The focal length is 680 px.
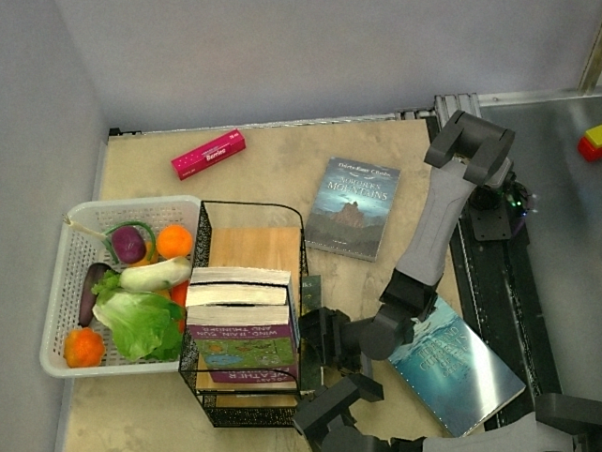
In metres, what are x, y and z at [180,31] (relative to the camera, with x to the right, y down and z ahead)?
(-0.240, -0.387, 1.370)

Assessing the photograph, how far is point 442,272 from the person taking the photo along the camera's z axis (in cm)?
105.8

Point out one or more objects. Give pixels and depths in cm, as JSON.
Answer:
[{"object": "green leafy cabbage", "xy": [133, 334], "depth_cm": 114.1}, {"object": "red yellow block", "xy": [584, 145], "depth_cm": 139.2}, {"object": "dark blue grey book", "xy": [366, 193], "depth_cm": 137.6}]

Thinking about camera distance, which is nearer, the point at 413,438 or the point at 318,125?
the point at 413,438

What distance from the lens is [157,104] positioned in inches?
60.32

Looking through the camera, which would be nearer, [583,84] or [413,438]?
[413,438]

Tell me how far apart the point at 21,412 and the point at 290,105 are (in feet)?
2.80

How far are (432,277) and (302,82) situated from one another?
2.088 feet

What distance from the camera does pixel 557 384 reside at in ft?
3.77

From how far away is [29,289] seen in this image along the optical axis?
1.12 metres

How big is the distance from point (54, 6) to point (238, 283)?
29.25 inches

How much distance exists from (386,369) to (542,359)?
26.8cm

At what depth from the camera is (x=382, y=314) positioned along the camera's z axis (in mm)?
1018

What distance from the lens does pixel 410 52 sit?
1.44m

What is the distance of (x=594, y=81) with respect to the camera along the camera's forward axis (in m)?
1.47

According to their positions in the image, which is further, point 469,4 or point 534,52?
point 534,52

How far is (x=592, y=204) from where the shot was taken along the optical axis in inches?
53.03

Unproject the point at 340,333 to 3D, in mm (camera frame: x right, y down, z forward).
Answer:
(65, 175, 1112)
